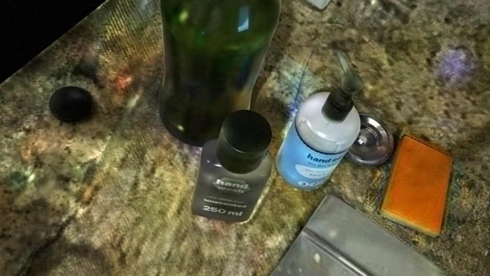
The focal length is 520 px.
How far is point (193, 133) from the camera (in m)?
0.598
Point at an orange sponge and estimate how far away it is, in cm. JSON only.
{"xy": [425, 172], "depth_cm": 64.4}
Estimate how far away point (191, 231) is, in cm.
57.7
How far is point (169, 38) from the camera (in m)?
0.484
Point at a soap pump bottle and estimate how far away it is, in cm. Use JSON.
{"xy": [309, 141], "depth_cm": 53.2}
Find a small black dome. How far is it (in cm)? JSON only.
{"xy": [61, 100], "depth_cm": 62.1}
